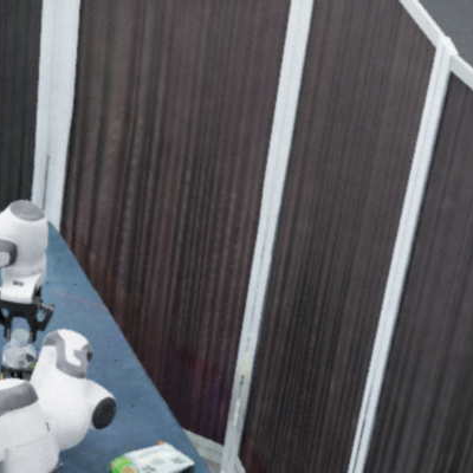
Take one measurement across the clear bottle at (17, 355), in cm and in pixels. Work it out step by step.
Actual size ≈ 7.2 cm
Edges: (2, 354), (36, 357)
Size in pixels = √((36 - 2)² + (357 - 354)²) = 34 px
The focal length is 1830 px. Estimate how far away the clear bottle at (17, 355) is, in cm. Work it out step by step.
Depth = focal length × actual size / size in pixels = 1830 × 7.2 / 34 = 387.5 cm
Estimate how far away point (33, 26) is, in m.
4.368
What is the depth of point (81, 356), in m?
3.542
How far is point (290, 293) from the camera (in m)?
4.291
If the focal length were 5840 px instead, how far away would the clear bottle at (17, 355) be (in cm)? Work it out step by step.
Depth = focal length × actual size / size in pixels = 5840 × 7.2 / 34 = 1236.7 cm
